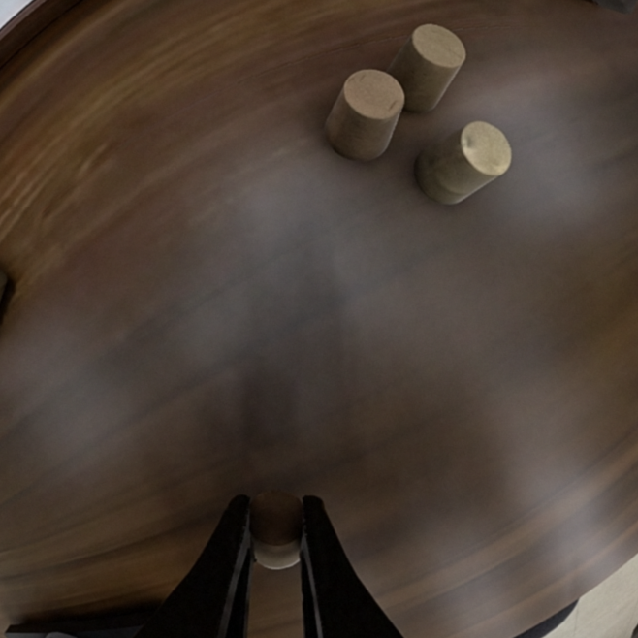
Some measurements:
Q: From this vantage point, how far off is the tan cork located at (428, 52)? Tell me briefly.
A: 7.9 centimetres, roughly.
Q: Say whether the pale cork located at (477, 164) sits closer to the lens than point (334, 430) does. Reply YES or NO.
A: YES
Q: Report the depth value at point (533, 270). Tell me briefly.
A: 12.0 centimetres or so.
Q: I'm wondering how far point (334, 430) is from the pale cork located at (477, 164). Tell me briefly.
A: I'd say 9.7 centimetres.
